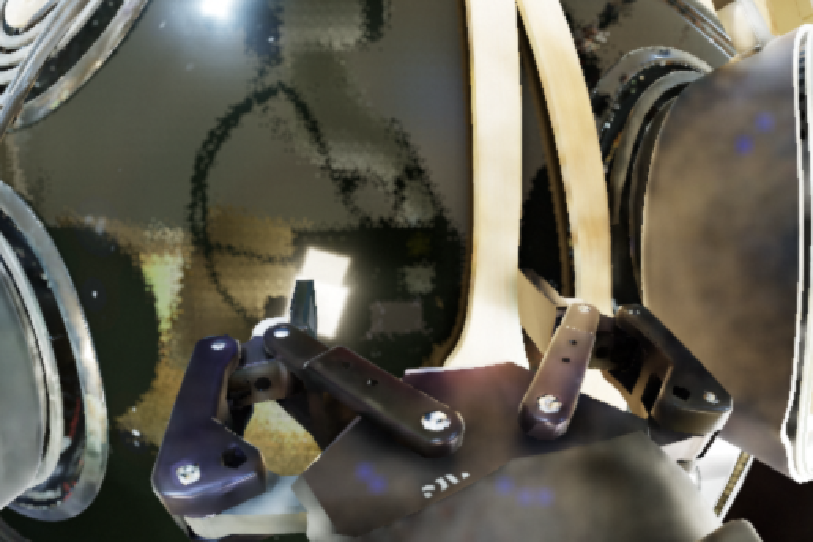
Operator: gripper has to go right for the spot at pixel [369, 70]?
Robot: no
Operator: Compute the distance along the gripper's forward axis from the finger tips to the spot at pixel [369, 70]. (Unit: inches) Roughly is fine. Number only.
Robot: 1
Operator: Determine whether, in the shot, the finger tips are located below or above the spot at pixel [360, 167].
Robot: below
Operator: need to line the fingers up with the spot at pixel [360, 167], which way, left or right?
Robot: left
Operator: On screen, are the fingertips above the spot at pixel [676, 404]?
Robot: yes
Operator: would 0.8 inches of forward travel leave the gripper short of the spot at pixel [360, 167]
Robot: no
